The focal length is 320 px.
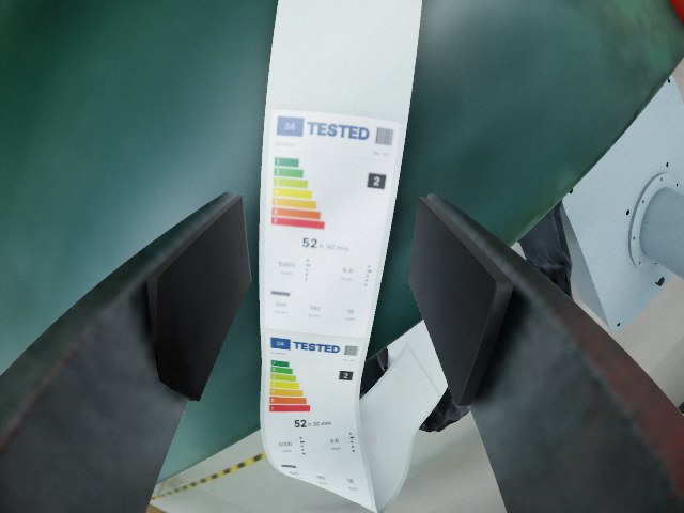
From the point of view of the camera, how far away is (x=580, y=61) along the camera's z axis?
0.314 feet

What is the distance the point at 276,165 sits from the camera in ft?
0.371

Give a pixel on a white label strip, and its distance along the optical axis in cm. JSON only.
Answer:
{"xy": [317, 448], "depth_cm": 14.1}

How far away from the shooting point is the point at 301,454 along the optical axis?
139 mm

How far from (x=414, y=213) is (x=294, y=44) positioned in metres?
0.081

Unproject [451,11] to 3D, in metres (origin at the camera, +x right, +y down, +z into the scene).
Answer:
(0.043, -0.095, 0.092)

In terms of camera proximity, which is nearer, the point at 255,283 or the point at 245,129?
the point at 245,129

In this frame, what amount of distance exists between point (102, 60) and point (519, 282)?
6.78 inches

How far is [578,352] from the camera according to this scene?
0.027 meters

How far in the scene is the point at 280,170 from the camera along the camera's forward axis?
114 millimetres

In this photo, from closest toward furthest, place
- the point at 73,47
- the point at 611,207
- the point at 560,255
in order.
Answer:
the point at 73,47 → the point at 560,255 → the point at 611,207

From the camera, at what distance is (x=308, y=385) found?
0.155 m

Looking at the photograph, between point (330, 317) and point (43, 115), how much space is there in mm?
187

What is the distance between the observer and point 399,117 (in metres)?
0.106

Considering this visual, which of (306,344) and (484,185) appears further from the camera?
(306,344)

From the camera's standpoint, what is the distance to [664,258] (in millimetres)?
433

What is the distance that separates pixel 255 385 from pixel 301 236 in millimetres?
99

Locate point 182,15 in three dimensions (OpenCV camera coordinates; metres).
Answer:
(-0.065, -0.098, 0.091)
